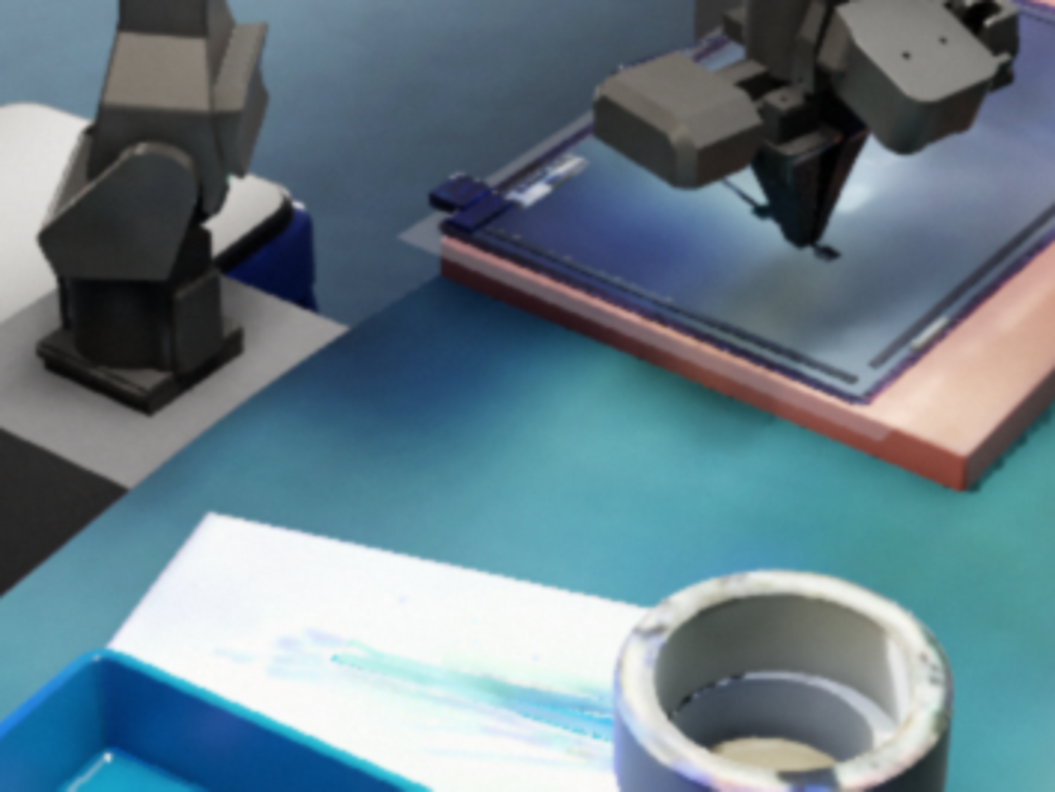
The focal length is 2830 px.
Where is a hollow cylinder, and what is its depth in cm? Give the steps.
Position in the image: (824, 632)
Edge pixels: (614, 681), (953, 681)
Apparent size = 953 - 614 = 339 px
True size: about 11.1 cm
Depth = focal length * true size / apparent size = 2830 * 11.1 / 339 = 92.7 cm
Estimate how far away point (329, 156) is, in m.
2.807
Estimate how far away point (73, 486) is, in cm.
116.4
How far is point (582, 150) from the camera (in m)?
1.343
